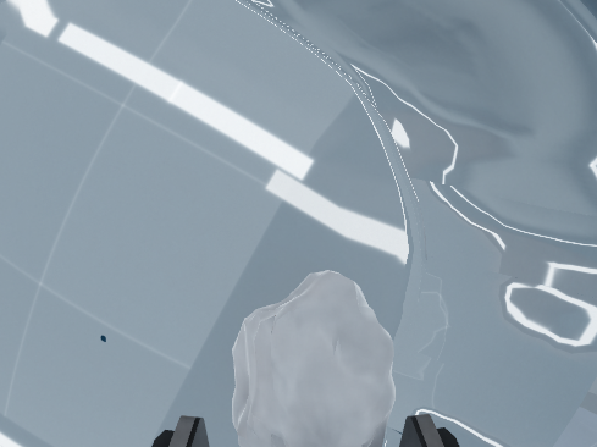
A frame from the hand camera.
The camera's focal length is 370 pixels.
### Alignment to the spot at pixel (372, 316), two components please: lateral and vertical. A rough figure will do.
right 2 cm and up 4 cm

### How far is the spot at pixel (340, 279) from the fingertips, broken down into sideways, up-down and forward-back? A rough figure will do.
right 1 cm, up 5 cm and forward 1 cm

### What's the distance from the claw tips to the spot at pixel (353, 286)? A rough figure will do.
5 cm

